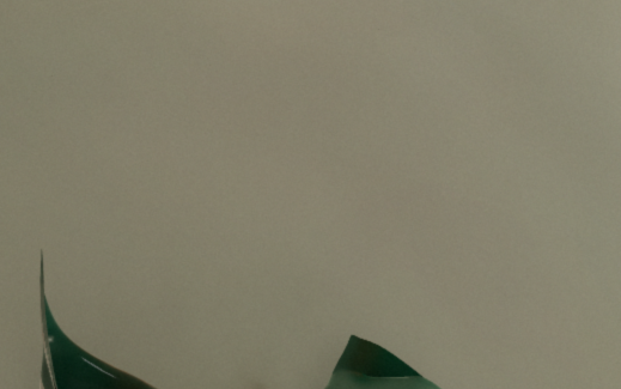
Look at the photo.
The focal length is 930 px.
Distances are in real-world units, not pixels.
The distance from point 90,324 to point 145,28 is 17.7 cm.
For point 90,324 versus point 561,386, closer to the camera is point 90,324.
From the viewpoint of this photo, point 434,132 is 44.4 cm away.
Seen from the camera, point 145,28 lies at a depth of 40.1 cm.
